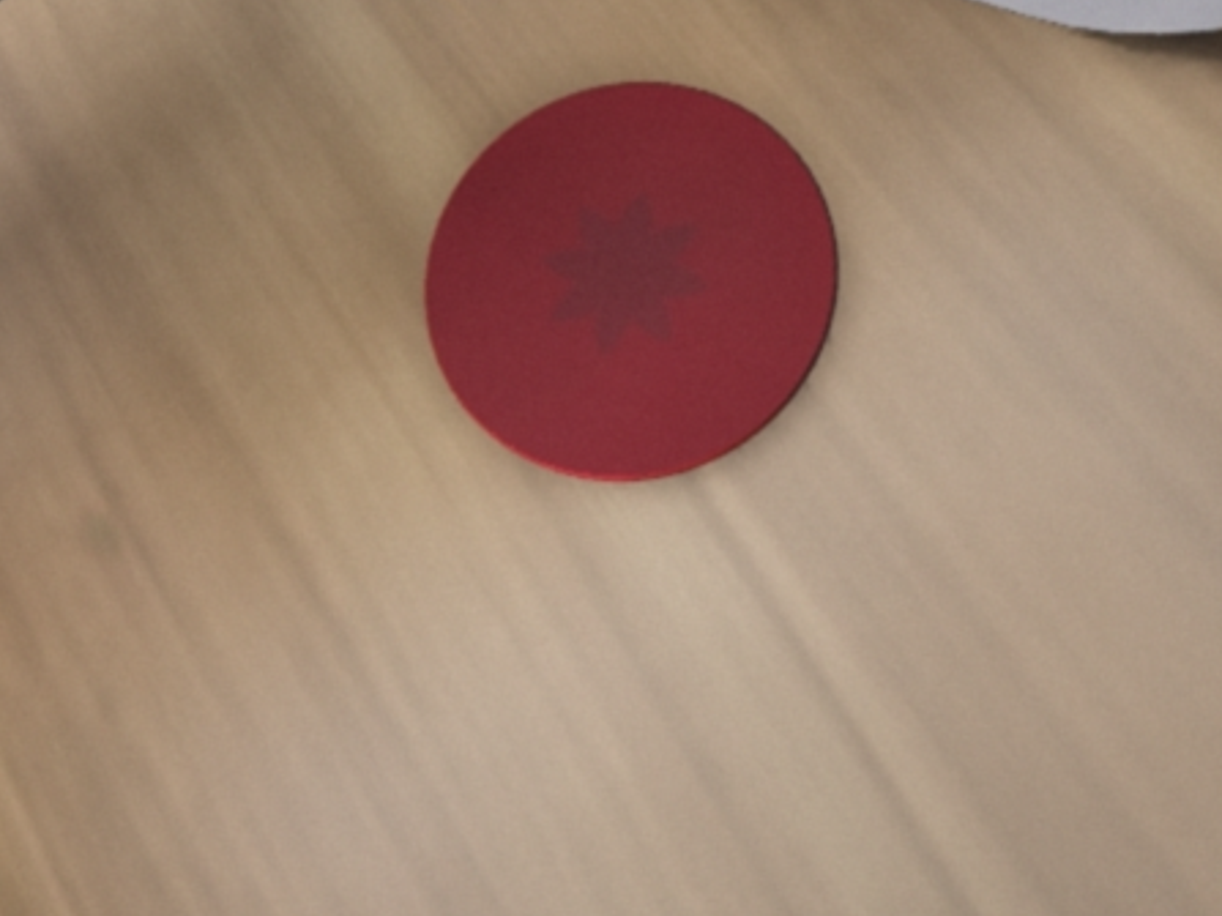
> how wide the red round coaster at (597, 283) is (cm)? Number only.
9.1
